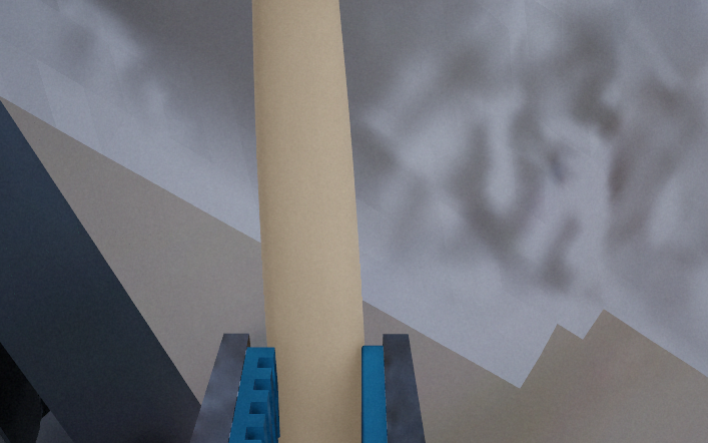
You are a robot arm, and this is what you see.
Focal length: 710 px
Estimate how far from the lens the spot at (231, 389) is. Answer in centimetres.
9.1
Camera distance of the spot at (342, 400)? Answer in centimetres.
9.9
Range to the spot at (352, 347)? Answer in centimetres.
9.8
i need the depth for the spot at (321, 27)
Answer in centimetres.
8.9
